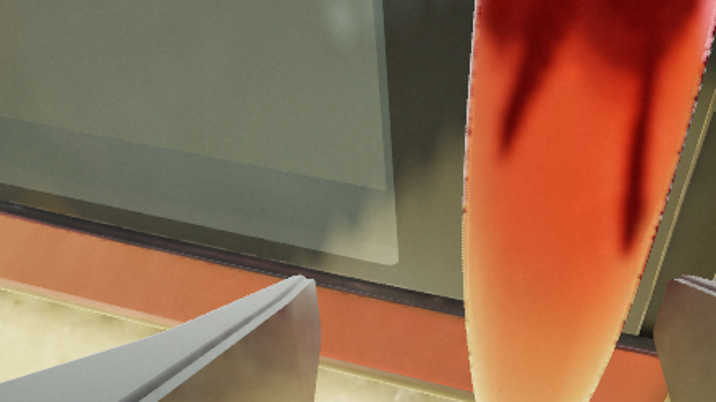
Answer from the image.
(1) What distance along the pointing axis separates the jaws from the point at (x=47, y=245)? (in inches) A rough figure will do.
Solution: 4 inches more.
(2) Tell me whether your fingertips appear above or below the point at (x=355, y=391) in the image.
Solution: The fingertips appear above the point at (x=355, y=391) in the image.
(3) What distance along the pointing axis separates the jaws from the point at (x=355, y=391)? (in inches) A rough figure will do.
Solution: 3 inches more.
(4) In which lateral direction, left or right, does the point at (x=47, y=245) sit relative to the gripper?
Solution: Left, no doubt.
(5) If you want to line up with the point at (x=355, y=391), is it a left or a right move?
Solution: Left for the point at (x=355, y=391).
